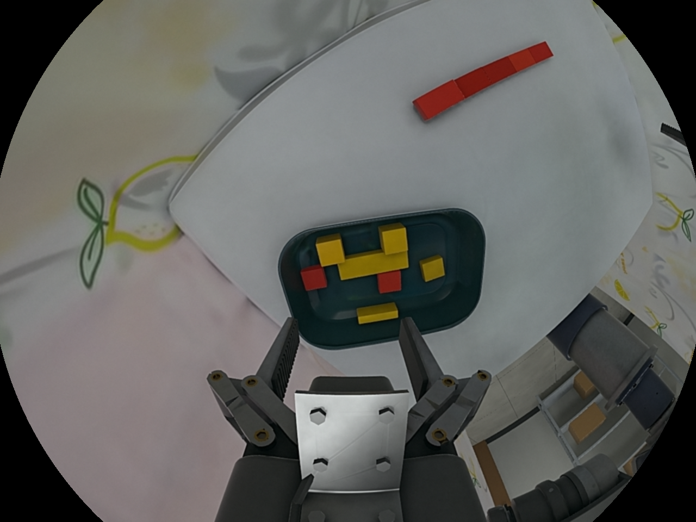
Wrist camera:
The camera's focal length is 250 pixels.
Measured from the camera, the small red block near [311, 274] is 12.2 in away.
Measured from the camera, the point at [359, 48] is 8.5 in away.
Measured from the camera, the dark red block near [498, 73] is 8.5 in away.
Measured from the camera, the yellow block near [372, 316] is 13.0 in away.
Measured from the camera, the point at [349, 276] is 12.4 in away.
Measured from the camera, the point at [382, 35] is 8.2 in away.
